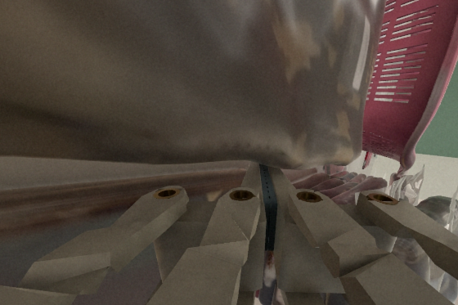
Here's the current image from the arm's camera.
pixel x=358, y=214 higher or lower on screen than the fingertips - Lower
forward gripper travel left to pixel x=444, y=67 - 4.3 in
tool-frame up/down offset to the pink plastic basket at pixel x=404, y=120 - Up: 1.2 in
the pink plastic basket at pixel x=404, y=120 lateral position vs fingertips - Right: 8.1 in
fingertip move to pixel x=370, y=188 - Right: 7.6 in, down: 3.1 in, forward: 6.3 in
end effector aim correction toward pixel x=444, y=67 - Right: 7.8 in, up: 3.3 in
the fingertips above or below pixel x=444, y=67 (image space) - Below
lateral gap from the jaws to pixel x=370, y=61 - Right: 3.5 in
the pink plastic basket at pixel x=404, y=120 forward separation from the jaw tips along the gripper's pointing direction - 5.9 in
